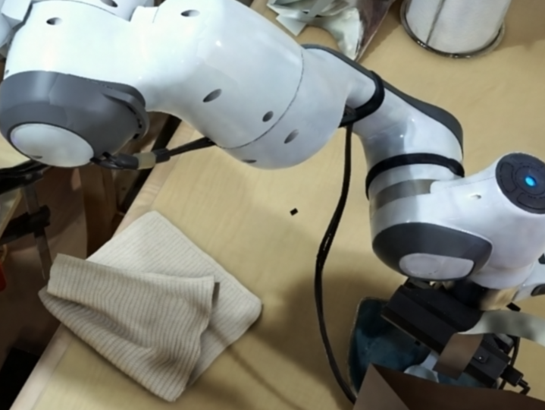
Q: From the camera, how far is the beige cloth at (129, 308) in cm? Say it as you would aloud.
A: one hundred thirty-five centimetres
Q: Of pixel (242, 63) and pixel (298, 20), which is a longer way from the camera?
A: pixel (298, 20)
Q: Guess how far pixel (380, 39) is from the lens. In cm, please. Say it as you would aloud.
A: one hundred seventy centimetres
Q: Let me check the distance from pixel (298, 20) to the beige cloth at (129, 308). In cm, please. Say it as you would aloud.
A: fifty-six centimetres
